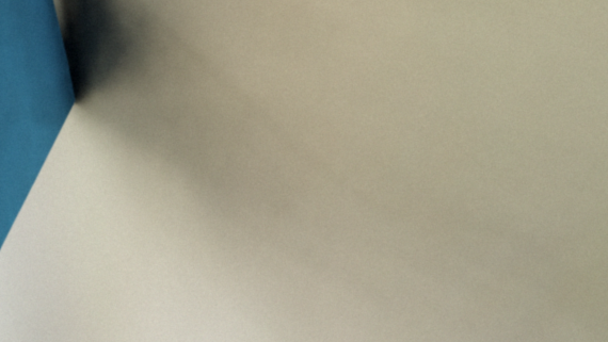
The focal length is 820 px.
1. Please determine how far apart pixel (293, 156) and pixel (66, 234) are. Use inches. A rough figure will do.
approximately 2 inches
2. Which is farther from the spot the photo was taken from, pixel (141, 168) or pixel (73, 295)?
pixel (73, 295)
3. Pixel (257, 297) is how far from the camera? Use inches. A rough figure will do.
approximately 3 inches
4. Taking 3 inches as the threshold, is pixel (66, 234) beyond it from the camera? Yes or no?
yes
